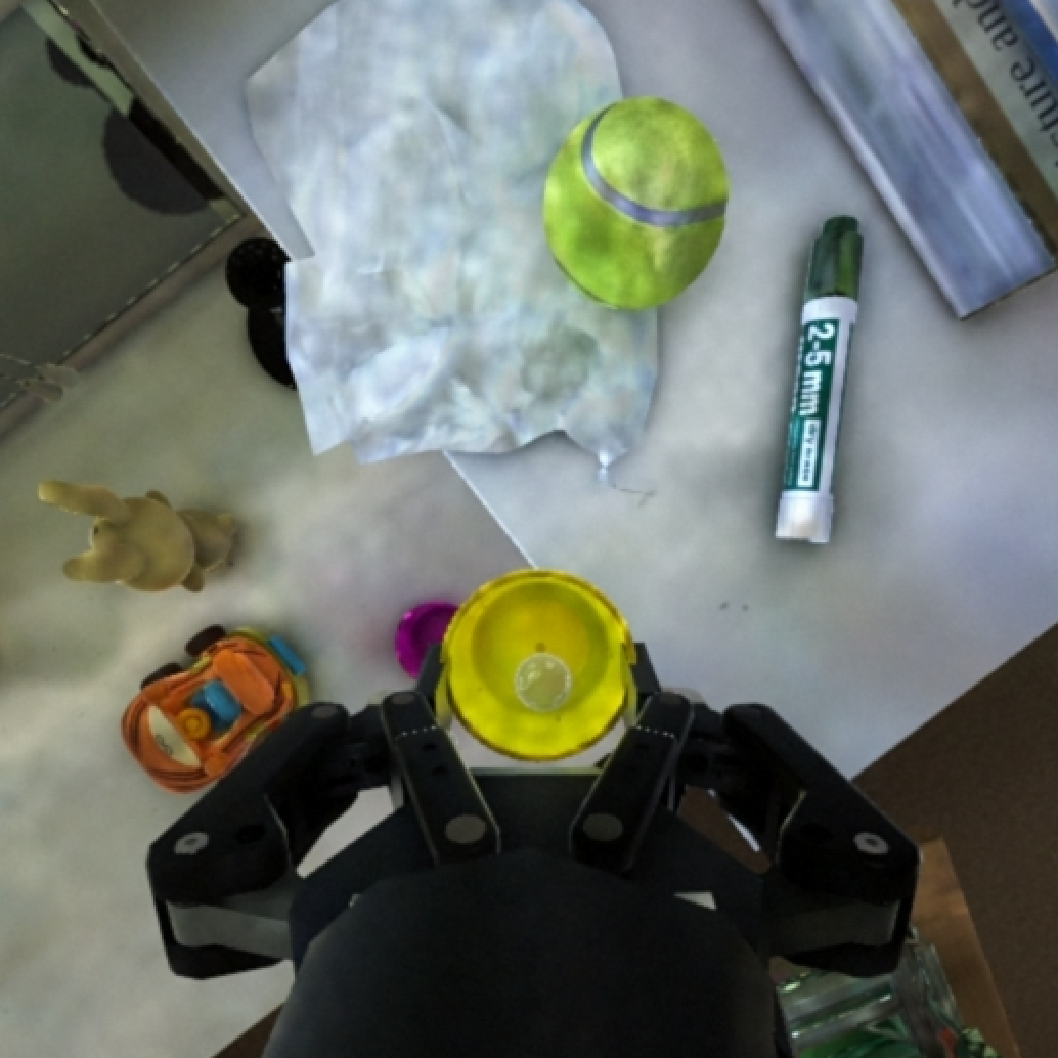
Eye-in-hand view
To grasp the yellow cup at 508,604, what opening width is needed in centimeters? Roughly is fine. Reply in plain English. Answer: Looks like 6 centimetres.
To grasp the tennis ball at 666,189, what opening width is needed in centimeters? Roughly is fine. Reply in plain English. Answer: Looks like 6 centimetres.
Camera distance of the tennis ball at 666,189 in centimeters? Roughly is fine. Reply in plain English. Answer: The tennis ball at 666,189 sits about 20 centimetres away.
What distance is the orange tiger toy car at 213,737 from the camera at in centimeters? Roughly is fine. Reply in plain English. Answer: It's about 45 centimetres away.
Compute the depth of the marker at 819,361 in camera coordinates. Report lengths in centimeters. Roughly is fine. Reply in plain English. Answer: Approximately 24 centimetres.
